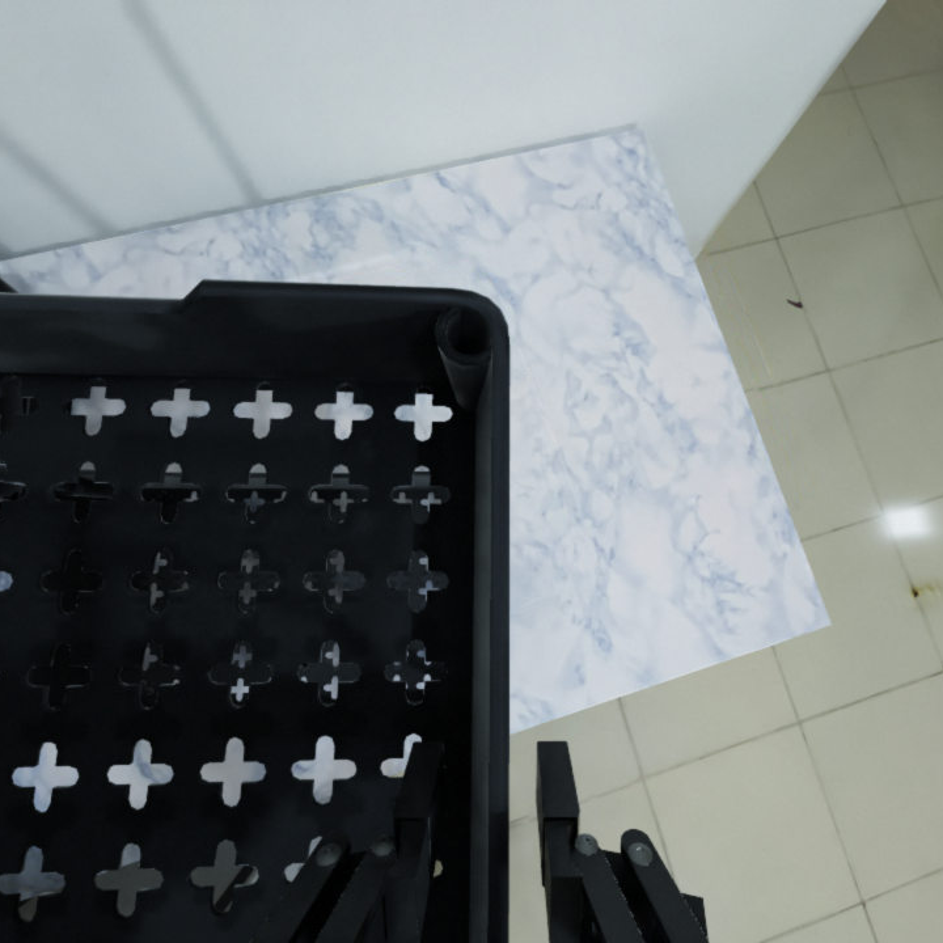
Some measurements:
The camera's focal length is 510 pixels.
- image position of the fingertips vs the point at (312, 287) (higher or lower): lower
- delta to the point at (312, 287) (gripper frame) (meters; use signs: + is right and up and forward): (-0.04, 0.12, 0.02)
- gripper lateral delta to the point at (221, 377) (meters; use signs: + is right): -0.09
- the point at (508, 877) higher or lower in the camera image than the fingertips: lower
